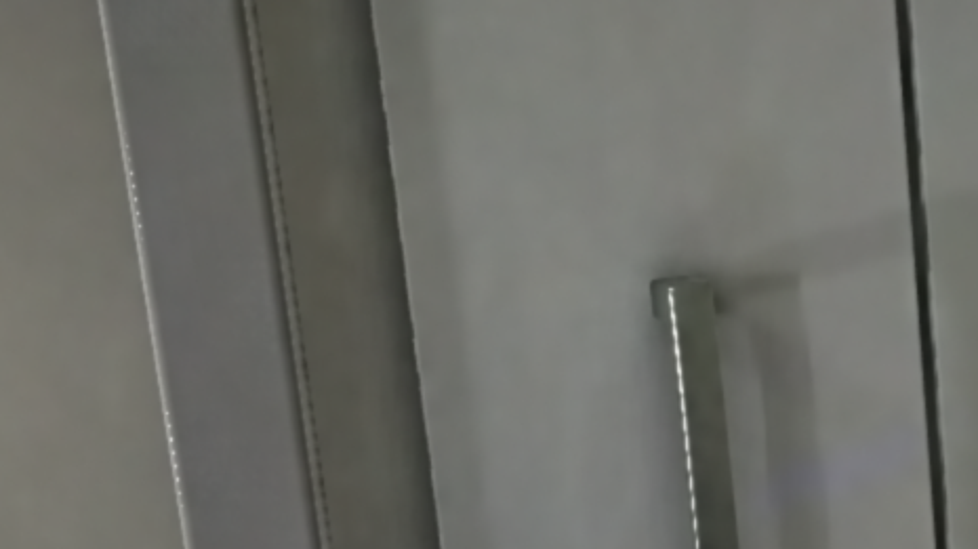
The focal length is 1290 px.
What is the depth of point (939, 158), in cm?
42.2
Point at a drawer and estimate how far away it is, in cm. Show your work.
Position in the image: (690, 19)
Edge pixels: (429, 450), (925, 413)
Apparent span = √((925 - 429)² + (450 - 413)²) = 497 px
Physical span ≈ 16.3 cm
Depth = focal length × physical span / apparent span = 1290 × 16.3 / 497 = 42.3 cm
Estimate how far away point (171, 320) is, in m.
0.364
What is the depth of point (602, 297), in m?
0.404
